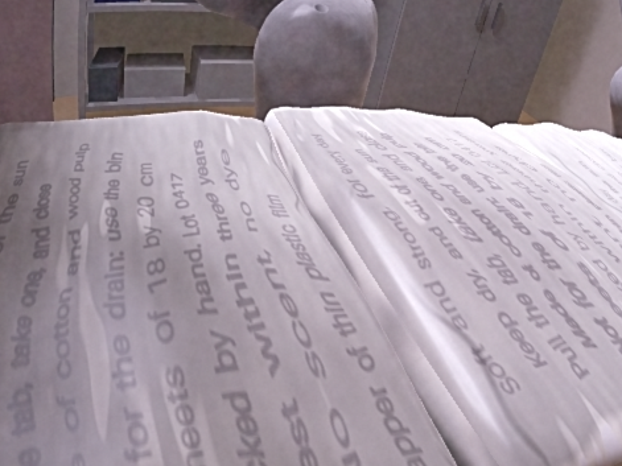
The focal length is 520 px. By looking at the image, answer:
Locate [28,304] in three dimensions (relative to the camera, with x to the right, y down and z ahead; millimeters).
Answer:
(-31, 7, 51)

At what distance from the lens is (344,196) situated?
7.8 centimetres

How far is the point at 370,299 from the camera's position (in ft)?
0.212

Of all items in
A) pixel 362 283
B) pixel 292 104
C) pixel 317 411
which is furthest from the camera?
pixel 292 104

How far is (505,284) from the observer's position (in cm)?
6.3

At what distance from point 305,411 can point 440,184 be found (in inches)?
1.96

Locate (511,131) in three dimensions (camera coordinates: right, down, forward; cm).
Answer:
(5.0, -2.7, 12.3)

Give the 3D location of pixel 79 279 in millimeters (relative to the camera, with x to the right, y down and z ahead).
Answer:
(-27, 5, 55)

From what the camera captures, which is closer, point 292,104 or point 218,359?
point 218,359

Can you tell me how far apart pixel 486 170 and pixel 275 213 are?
4.2 centimetres

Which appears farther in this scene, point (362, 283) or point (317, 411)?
point (362, 283)

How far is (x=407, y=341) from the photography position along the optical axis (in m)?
0.058

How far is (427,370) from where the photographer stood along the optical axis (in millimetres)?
55

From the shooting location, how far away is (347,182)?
0.081 m

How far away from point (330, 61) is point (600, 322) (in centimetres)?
37.1

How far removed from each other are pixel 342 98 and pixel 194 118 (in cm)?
34.6

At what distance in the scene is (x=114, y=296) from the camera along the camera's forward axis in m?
0.054

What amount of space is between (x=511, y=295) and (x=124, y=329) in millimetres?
46

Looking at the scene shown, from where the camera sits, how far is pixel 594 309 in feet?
0.203

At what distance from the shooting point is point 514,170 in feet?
0.309

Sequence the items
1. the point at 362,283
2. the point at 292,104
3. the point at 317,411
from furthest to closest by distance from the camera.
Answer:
the point at 292,104
the point at 362,283
the point at 317,411
